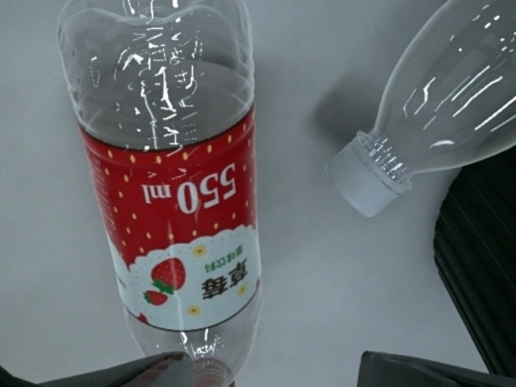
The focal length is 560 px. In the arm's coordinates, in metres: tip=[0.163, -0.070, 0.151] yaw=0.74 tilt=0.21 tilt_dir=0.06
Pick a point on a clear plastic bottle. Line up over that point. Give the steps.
Clear plastic bottle: at (181, 222)
Going straight down, the gripper lands at: (217, 127)
Gap right in the picture: about -0.015 m
Gap up in the picture: about -0.034 m
Picture right, in the arm's axes = (cos(yaw), sin(yaw)) = (cos(0.74), sin(0.74)) = (0.738, 0.674)
Picture up, in the arm's axes = (-sin(yaw), cos(yaw)) = (-0.674, 0.738)
Move = gap right * picture right + gap up * picture up = -0.015 * (0.738, 0.674) + (-0.034) * (-0.674, 0.738) = (0.012, -0.035) m
Goal = tip + move = (0.163, -0.070) + (0.012, -0.035) = (0.175, -0.105) m
Length of the move = sqrt(0.012^2 + (-0.035)^2) = 0.037 m
Lined up before moving (within 0.02 m)? 0.037 >= 0.02, so no
